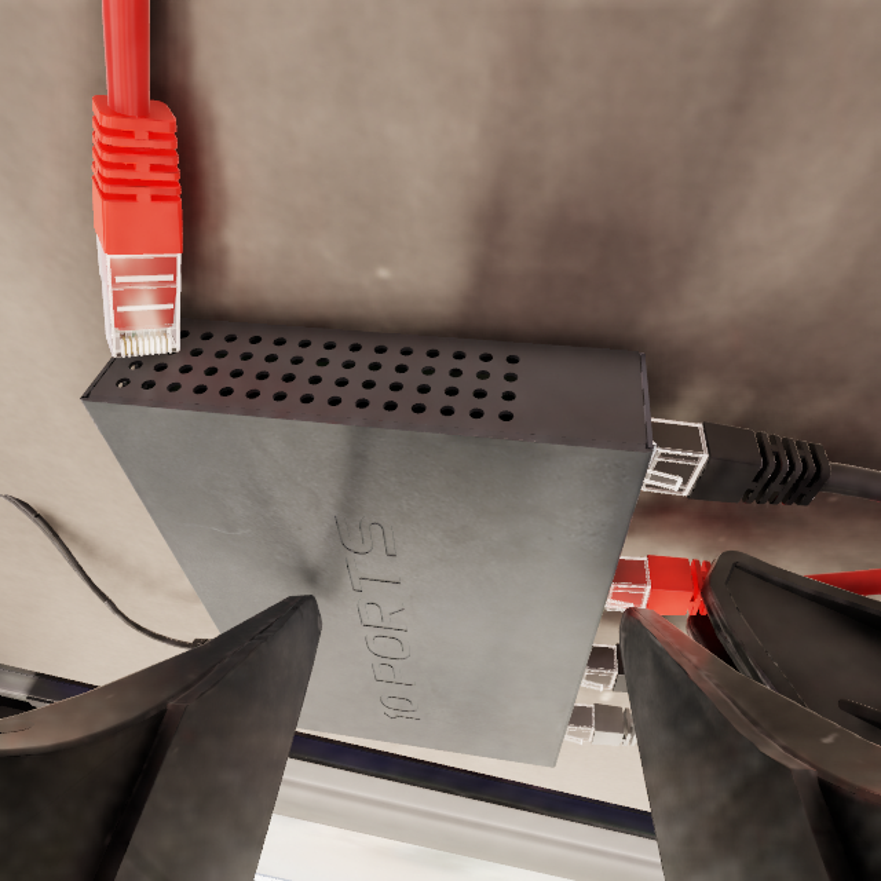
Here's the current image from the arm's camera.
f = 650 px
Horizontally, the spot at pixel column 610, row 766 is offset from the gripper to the right.
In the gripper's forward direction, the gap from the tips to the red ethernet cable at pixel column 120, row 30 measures 0.6 inches.
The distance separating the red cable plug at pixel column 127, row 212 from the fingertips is 3.8 inches.
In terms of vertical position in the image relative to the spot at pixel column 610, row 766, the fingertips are further up.
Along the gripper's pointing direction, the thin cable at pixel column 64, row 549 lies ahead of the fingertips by 1.5 inches.
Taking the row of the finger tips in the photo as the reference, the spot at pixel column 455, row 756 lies below it.
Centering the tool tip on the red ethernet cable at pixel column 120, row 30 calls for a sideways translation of 1.9 inches left.
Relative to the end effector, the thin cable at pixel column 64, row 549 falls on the left.
